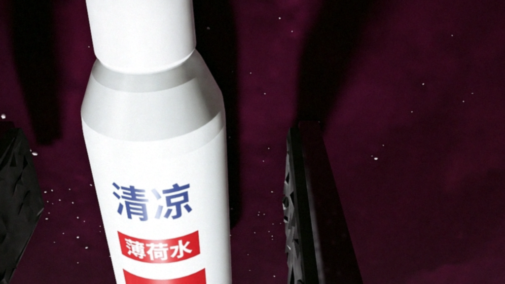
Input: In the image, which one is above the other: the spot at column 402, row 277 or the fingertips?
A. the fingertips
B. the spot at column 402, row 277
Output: A
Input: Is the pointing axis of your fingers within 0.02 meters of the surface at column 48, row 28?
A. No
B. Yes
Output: A
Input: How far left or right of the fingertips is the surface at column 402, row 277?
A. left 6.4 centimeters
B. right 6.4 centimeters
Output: B
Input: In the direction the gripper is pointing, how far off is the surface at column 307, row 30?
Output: 1.3 centimeters.
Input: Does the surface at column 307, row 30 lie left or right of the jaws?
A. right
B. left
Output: A
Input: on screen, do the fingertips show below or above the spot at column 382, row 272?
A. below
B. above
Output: B
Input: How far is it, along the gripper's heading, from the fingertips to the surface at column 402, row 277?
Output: 1.4 centimeters.
